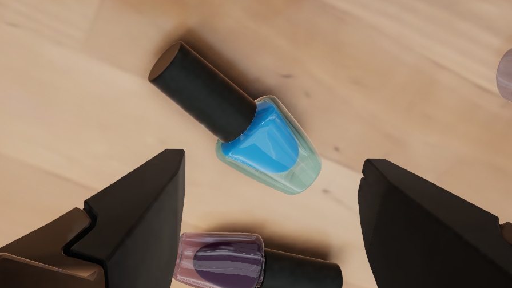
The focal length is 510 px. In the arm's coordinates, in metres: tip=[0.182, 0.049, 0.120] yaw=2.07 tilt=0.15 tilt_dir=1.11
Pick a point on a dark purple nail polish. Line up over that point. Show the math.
Dark purple nail polish: at (223, 275)
Going straight down, the gripper lands at: (245, 68)
Offset right in the image ≈ -0.007 m
Offset up in the image ≈ -0.071 m
Image right, in the arm's axes = (cos(yaw), sin(yaw)) = (cos(2.07), sin(2.07)) = (-0.479, 0.878)
Image up, in the arm's axes = (-sin(yaw), cos(yaw)) = (-0.878, -0.479)
Move = offset right * image right + offset up * image up = -0.007 * (-0.479, 0.878) + (-0.071) * (-0.878, -0.479) = (0.066, 0.028) m
Target = tip + move = (0.182, 0.049) + (0.066, 0.028) = (0.248, 0.077) m
Length of the move = sqrt(0.066^2 + 0.028^2) = 0.072 m
Lined up already (within 0.02 m)? 0.072 >= 0.02, so no
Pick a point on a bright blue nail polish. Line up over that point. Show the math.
Bright blue nail polish: at (285, 168)
Going straight down, the gripper lands at: (245, 68)
Offset right in the image ≈ 0.011 m
Offset up in the image ≈ -0.026 m
Image right, in the arm's axes = (cos(yaw), sin(yaw)) = (cos(2.07), sin(2.07)) = (-0.479, 0.878)
Image up, in the arm's axes = (-sin(yaw), cos(yaw)) = (-0.878, -0.479)
Move = offset right * image right + offset up * image up = 0.011 * (-0.479, 0.878) + (-0.026) * (-0.878, -0.479) = (0.018, 0.022) m
Target = tip + move = (0.182, 0.049) + (0.018, 0.022) = (0.200, 0.071) m
Length of the move = sqrt(0.018^2 + 0.022^2) = 0.028 m
Lined up already (within 0.02 m)? 0.028 >= 0.02, so no
